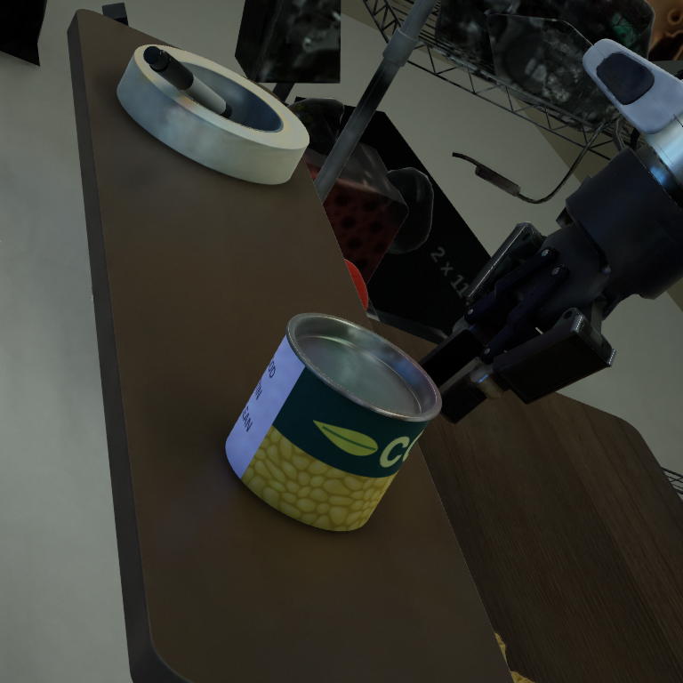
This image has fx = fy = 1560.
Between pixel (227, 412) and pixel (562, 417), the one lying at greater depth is pixel (562, 417).
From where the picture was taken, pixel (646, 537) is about one thousand seventy-one millimetres away.
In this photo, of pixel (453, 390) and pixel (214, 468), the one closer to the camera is pixel (214, 468).
